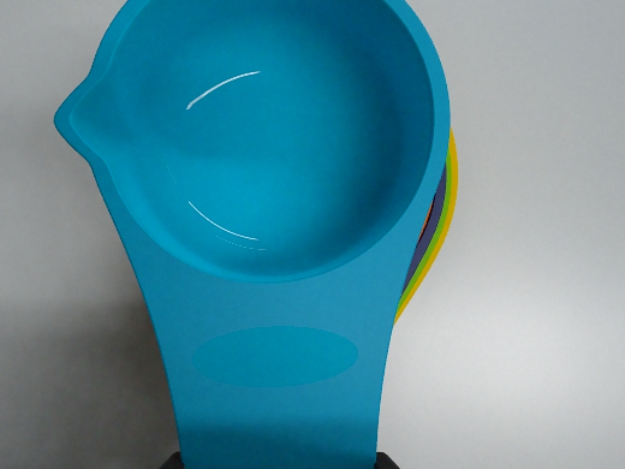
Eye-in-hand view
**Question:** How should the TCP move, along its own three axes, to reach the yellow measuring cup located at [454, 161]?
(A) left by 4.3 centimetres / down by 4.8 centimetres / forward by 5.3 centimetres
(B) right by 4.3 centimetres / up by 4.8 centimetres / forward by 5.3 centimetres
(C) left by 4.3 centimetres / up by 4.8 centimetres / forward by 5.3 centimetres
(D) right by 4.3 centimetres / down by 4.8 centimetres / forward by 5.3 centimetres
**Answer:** (B) right by 4.3 centimetres / up by 4.8 centimetres / forward by 5.3 centimetres

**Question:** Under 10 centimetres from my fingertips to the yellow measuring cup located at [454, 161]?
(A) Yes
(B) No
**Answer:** (A) Yes

